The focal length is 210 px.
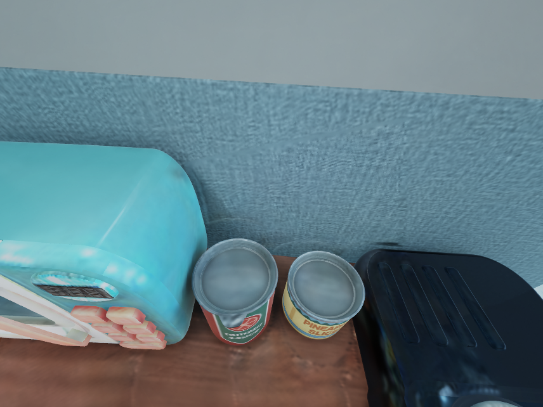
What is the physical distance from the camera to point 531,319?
20.2 centimetres

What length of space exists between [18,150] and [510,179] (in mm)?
384

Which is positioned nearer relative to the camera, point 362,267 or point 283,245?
point 362,267

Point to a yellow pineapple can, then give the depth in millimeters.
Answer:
(311, 331), 196 millimeters

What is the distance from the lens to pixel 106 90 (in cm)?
15.0

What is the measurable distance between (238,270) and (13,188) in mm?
150

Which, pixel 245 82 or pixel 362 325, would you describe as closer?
pixel 245 82

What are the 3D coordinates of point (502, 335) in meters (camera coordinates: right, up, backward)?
(0.194, -0.112, -0.190)

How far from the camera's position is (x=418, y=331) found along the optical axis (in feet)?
0.609

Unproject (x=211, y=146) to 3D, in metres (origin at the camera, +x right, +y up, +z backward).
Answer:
(-0.051, 0.048, -0.179)

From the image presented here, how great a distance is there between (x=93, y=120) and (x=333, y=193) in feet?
0.707

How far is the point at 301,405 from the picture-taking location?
6.91 inches

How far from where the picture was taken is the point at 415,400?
153mm

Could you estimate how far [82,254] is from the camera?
0.305 feet

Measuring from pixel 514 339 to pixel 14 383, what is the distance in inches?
16.70

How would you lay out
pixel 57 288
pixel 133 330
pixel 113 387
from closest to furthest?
pixel 57 288
pixel 133 330
pixel 113 387

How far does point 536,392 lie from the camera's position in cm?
16.3

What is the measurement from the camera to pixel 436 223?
0.235 meters
